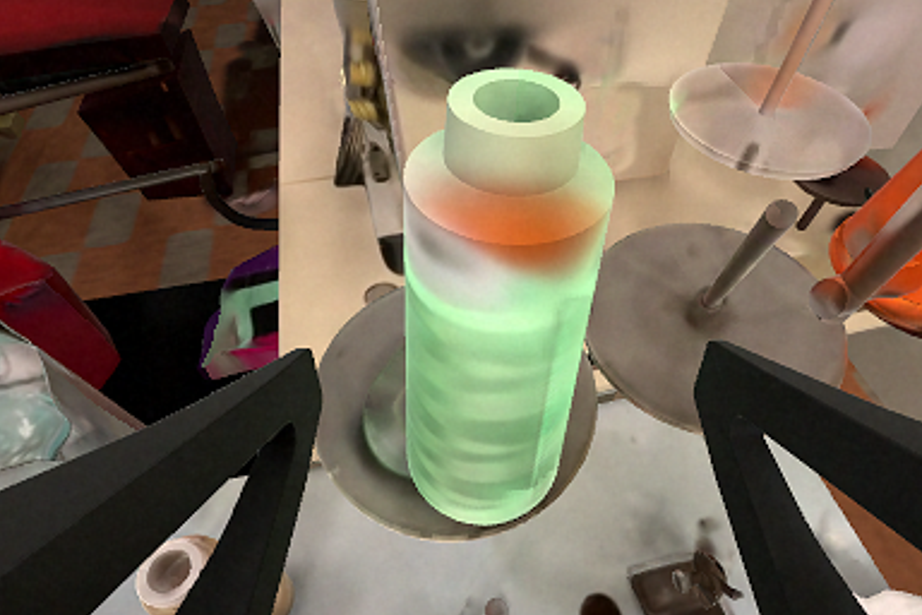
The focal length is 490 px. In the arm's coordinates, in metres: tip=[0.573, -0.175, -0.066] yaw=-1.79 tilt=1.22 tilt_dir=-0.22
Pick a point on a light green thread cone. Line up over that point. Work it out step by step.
Light green thread cone: pixel (469, 424)
Where the gripper would land: (503, 398)
Error right in the picture ≈ -0.008 m
Error up in the picture ≈ -0.001 m
Picture right, in the arm's axes = (cos(yaw), sin(yaw)) = (cos(-1.79), sin(-1.79)) = (-0.217, -0.976)
Picture up, in the arm's axes = (-sin(yaw), cos(yaw)) = (0.976, -0.217)
Move = error right · picture right + error up · picture up = -0.008 · (-0.217, -0.976) + (-0.001) · (0.976, -0.217) = (0.001, 0.008) m
New position = tip + move = (0.573, -0.175) + (0.001, 0.008) = (0.574, -0.167) m
Length of the move = √(0.001² + 0.008²) = 0.008 m
Lined up before moving (within 0.02 m)? 0.008 < 0.02, so yes
